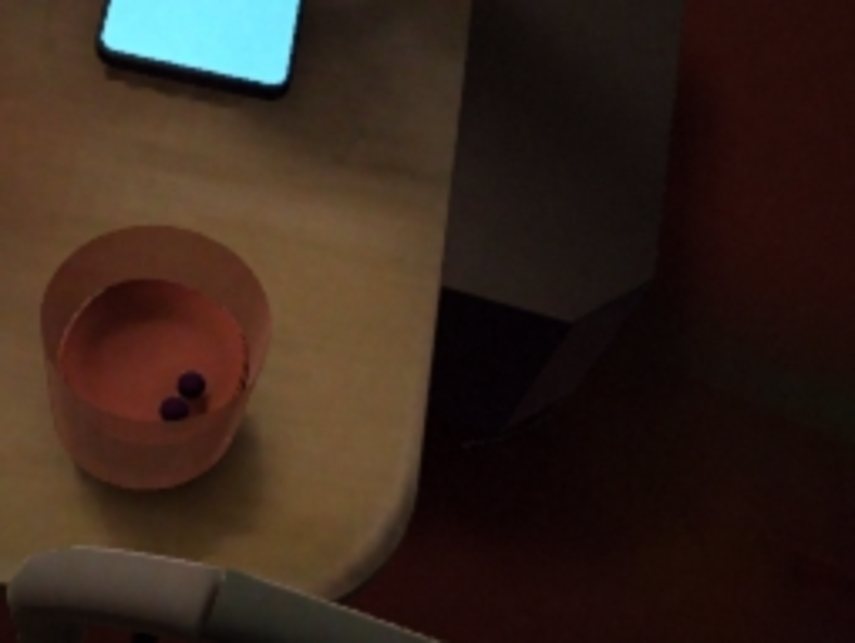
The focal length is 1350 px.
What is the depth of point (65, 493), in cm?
43.2
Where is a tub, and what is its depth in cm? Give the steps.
Location: (176, 452)
Opposite edges: (156, 226), (156, 488)
Apparent size = 488 - 226 = 262 px
Actual size ≈ 8.4 cm
Depth = focal length · actual size / apparent size = 1350 · 8.4 / 262 = 43.3 cm
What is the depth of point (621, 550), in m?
1.236
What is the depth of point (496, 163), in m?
1.082
